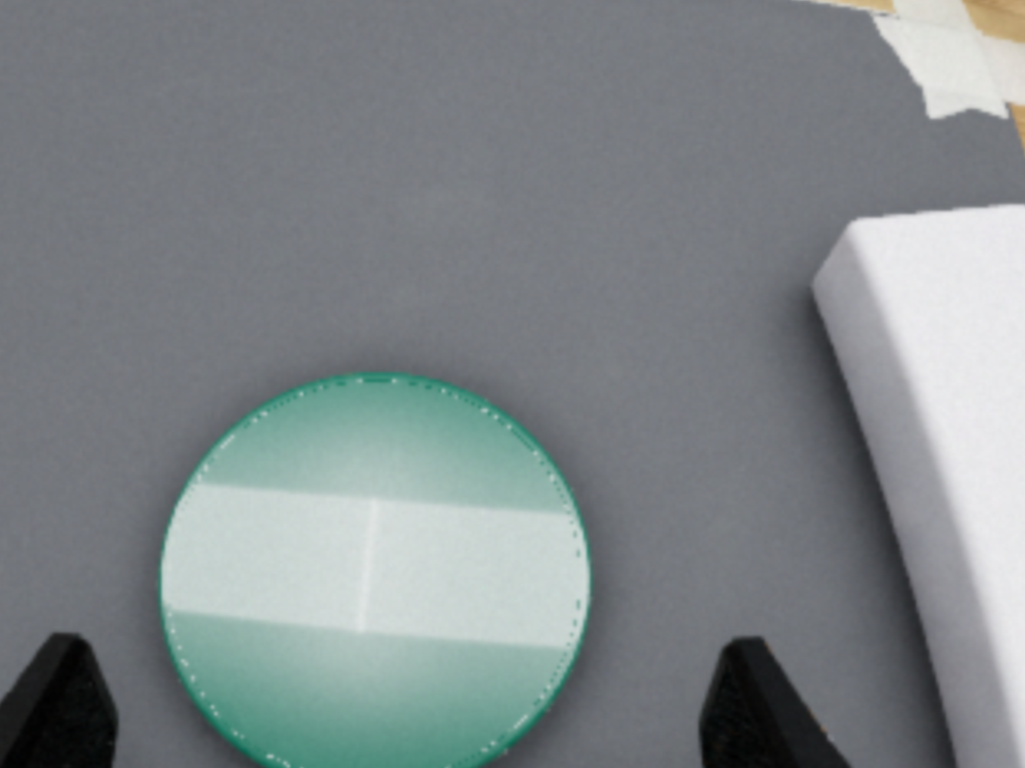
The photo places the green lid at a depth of 17.6 cm.
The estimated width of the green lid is 8.5 cm.
